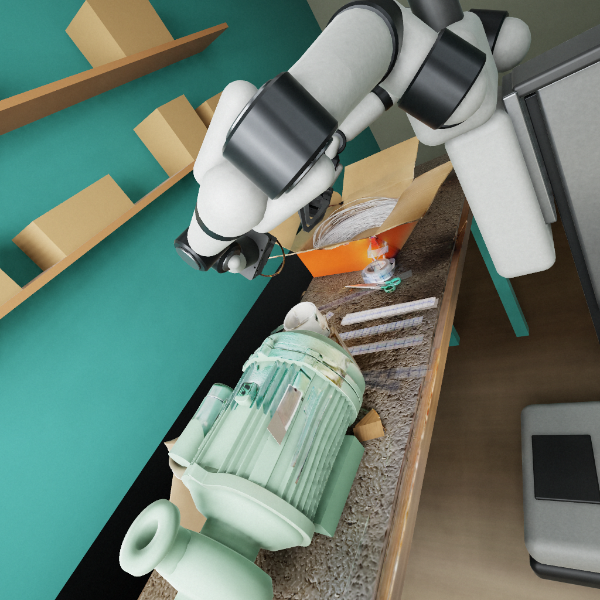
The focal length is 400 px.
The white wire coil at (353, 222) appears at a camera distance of 52.9 inches.
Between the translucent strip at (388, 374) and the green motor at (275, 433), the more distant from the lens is the translucent strip.
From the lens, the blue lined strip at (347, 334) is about 36.3 inches away.
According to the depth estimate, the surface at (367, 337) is 34.6 inches from the camera.
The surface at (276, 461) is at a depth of 19.8 inches.
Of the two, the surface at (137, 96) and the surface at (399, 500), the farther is the surface at (137, 96).
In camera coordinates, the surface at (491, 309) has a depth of 80.2 inches.
